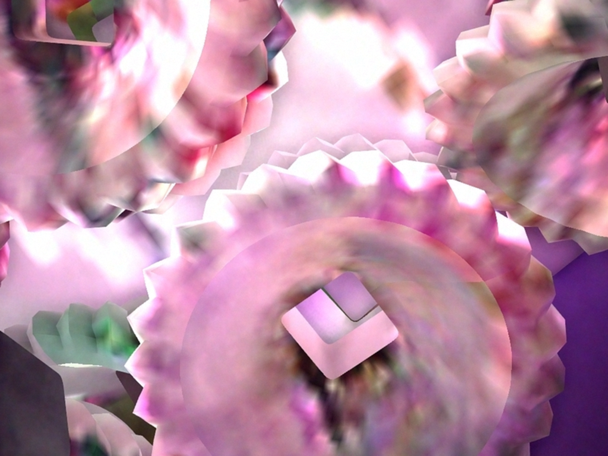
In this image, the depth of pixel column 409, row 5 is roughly 5.2 inches.
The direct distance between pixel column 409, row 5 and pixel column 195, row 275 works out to 2.9 inches.
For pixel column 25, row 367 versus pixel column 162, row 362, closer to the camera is pixel column 25, row 367.
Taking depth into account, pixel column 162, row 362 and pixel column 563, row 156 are 2.8 inches apart.
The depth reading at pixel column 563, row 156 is 4.4 inches.
